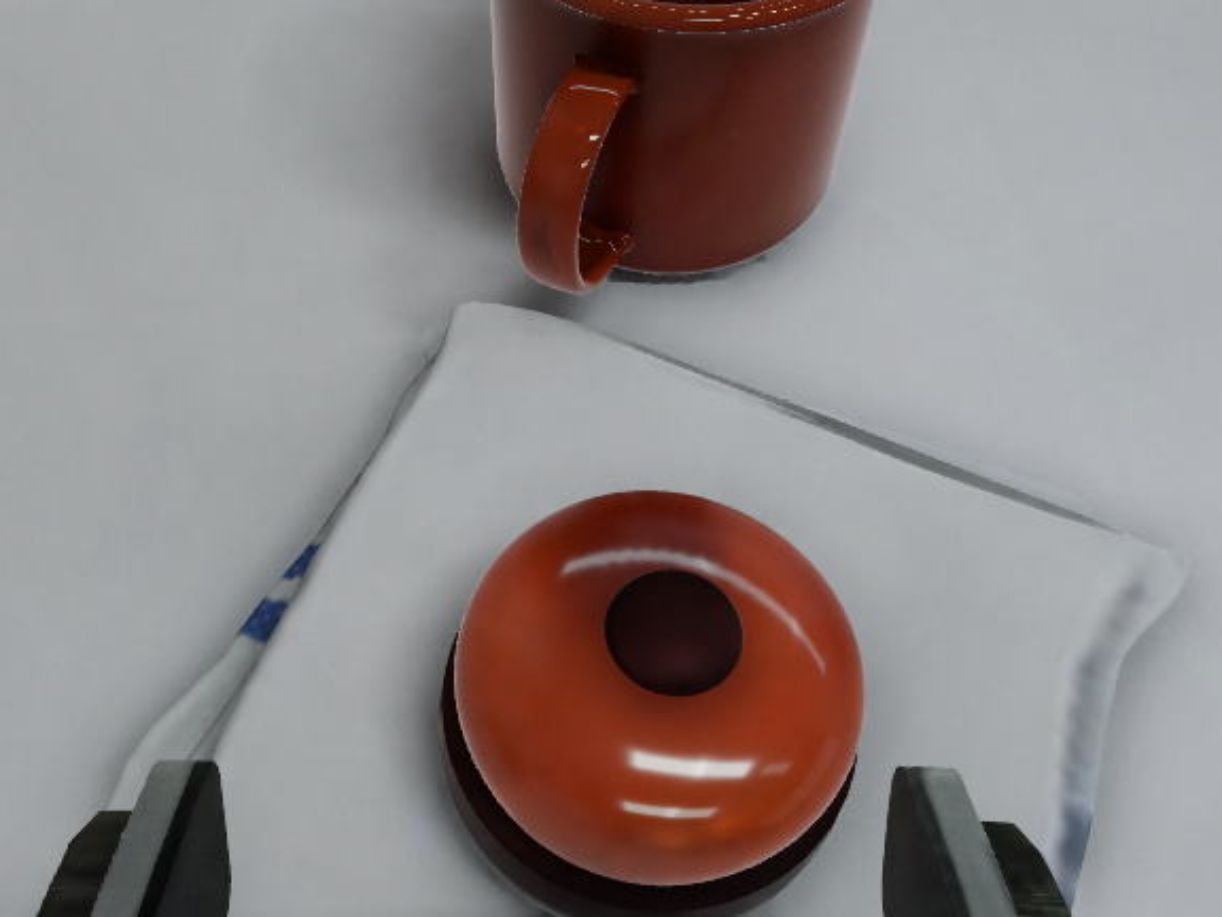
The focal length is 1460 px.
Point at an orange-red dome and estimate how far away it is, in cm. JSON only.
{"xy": [654, 775], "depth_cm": 20.9}
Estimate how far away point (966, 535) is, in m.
0.278
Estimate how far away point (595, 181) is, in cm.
30.4
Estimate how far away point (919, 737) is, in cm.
25.4
